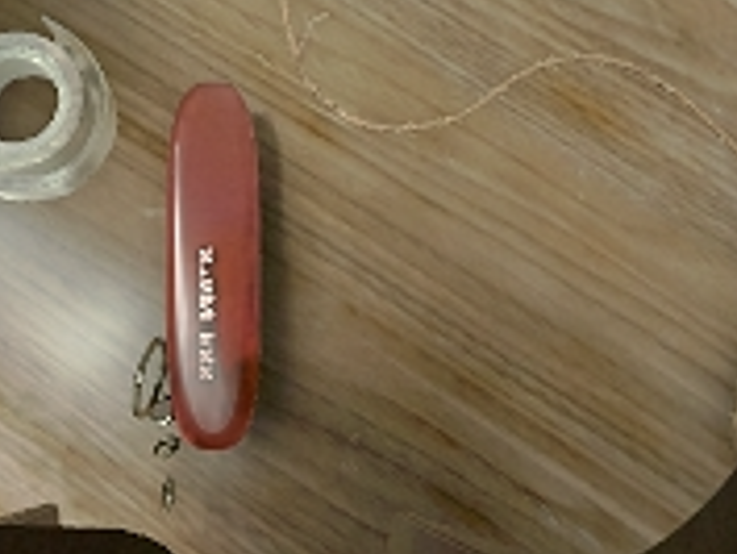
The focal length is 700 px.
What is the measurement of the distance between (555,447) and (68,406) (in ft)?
0.531

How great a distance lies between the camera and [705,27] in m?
0.268

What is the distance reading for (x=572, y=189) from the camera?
0.256 meters

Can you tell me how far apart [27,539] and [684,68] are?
0.276 m

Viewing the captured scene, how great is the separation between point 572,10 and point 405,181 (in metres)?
0.087

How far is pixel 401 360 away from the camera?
242 mm

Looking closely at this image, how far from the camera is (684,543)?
0.223 ft

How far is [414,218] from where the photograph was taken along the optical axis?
9.63 inches

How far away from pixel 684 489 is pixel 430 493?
0.084 meters

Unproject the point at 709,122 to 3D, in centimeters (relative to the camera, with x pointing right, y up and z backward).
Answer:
(11.2, 5.5, -26.4)

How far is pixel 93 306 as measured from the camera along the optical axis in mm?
222

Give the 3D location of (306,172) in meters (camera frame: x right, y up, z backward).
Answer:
(-0.025, 0.037, -0.238)

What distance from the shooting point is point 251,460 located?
231 millimetres

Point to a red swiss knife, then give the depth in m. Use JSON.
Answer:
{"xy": [218, 389], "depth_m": 0.200}

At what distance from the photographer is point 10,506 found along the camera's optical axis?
0.214m
